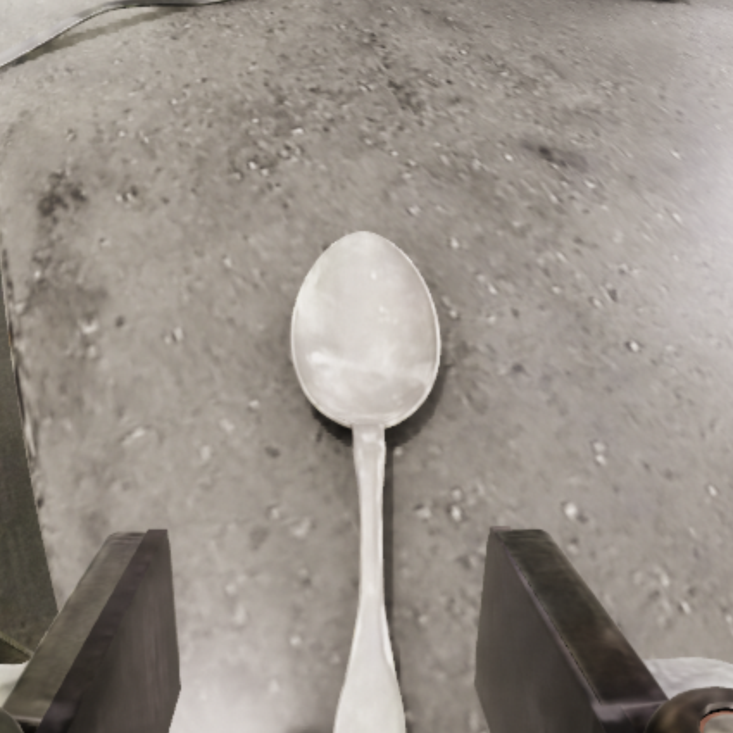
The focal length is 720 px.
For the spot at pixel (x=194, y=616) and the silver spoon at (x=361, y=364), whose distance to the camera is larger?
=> The silver spoon at (x=361, y=364).
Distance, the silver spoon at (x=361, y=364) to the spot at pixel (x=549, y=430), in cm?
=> 5.2cm.
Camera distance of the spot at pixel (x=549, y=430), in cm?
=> 18.1cm.
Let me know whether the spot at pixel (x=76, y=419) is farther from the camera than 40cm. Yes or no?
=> No.
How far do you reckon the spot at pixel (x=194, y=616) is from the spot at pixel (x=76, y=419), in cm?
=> 6.5cm.
